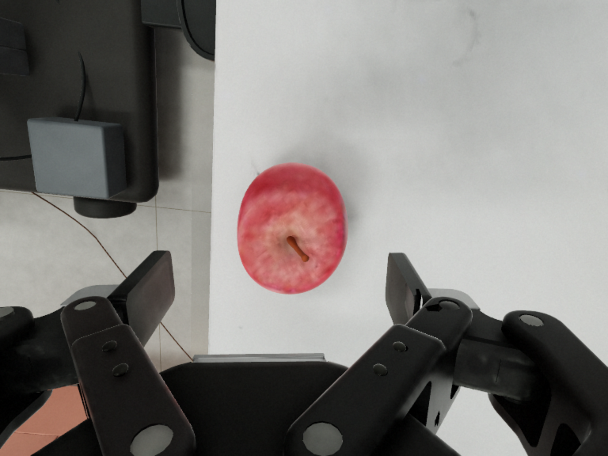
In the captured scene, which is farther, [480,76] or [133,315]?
[480,76]

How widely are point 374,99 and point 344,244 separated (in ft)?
0.317

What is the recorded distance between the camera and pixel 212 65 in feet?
2.343

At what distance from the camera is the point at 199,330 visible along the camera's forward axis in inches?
36.30

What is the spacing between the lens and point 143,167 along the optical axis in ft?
2.156

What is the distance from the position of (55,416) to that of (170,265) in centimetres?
103.8

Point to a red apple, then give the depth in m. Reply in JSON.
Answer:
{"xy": [300, 209], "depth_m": 0.186}

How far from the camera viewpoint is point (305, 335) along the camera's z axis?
288 millimetres

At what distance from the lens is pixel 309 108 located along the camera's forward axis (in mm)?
230

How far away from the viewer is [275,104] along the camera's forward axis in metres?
0.229

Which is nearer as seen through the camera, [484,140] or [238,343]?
[484,140]

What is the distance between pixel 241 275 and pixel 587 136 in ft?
0.837

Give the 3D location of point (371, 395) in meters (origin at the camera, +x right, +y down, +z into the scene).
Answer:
(0.012, 0.029, 0.061)

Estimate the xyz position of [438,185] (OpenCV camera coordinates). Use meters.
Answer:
(0.093, -0.029, 0.247)

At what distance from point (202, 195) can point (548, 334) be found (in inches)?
30.68

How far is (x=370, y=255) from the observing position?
26.5 centimetres

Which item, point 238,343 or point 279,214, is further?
point 238,343

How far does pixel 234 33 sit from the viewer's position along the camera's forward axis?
0.216m
